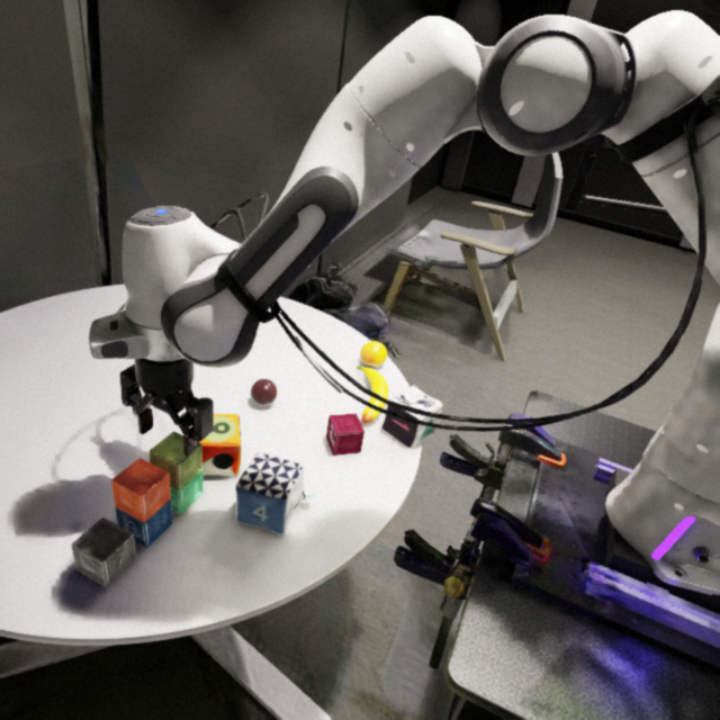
Prompt: Please tell me the depth of the square plush toy at (260,487) as seen from the camera. Measure in mm.
Response: 810

Prompt: Please tell me the depth of the green cube at (197,485) as seen from the camera. Measure in mm.
Response: 870

Prompt: Please tell me the depth of the blue cube at (151,532) as seen from the camera. Measure in mm.
Response: 791

Prompt: Please tell me the depth of the dark red toy plum at (266,394) as seen from the camera. Measure in mm.
Response: 1067

Prompt: Please tell me the depth of the orange cube at (145,496) as seen from the camera. Measure in mm.
Response: 747

Prompt: Please tell me the depth of the grey cube at (105,549) as seen from the camera. Measure in mm.
Response: 721

